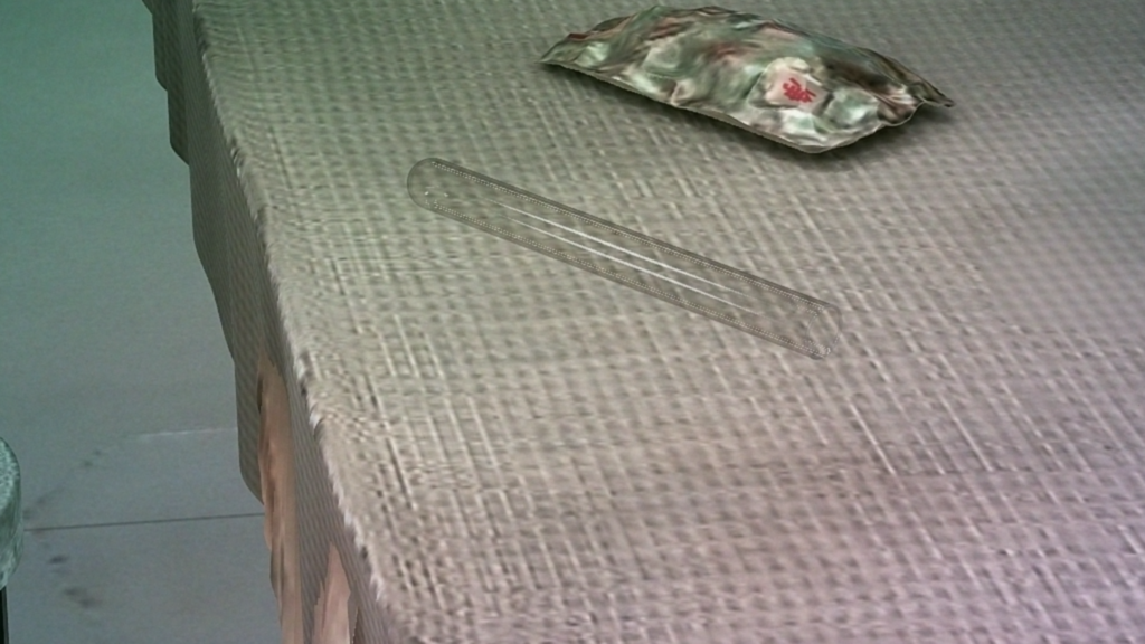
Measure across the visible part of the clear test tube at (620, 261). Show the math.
True size ≈ 2.0 cm
Opposite edges: (613, 281), (633, 230)
Size in the image = √((633 − 613)² + (281 − 230)²) = 55 px
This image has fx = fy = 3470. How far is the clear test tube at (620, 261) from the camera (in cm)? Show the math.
Depth = focal length × true size / size in the image = 3470 × 2.0 / 55 = 126.2 cm
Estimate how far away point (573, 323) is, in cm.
122.7
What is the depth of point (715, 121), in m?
1.409
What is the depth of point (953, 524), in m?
1.094
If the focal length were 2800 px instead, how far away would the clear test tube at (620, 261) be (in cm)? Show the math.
Depth = focal length × true size / size in the image = 2800 × 2.0 / 55 = 101.8 cm
